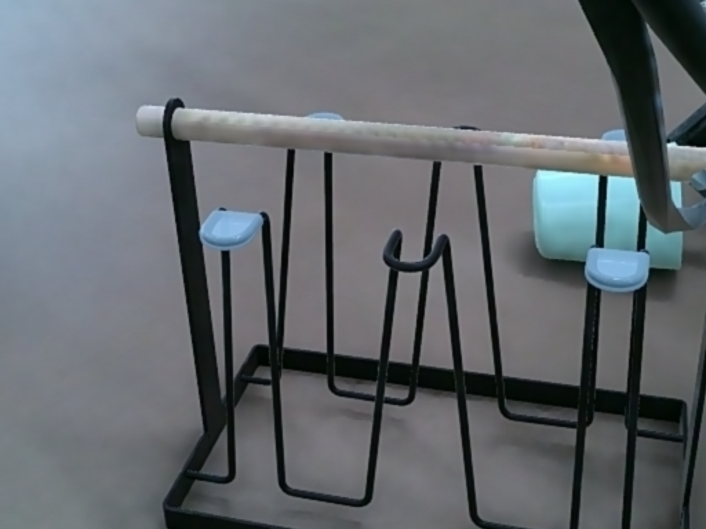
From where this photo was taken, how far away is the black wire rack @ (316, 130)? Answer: 16.1 inches
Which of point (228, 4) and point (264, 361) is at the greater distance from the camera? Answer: point (228, 4)
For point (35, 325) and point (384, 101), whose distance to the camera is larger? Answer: point (384, 101)
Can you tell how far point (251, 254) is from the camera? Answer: 26.6 inches
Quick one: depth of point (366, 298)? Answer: 24.6 inches
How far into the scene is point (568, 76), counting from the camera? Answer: 36.4 inches
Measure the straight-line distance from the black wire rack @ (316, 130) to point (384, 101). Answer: 19.3 inches
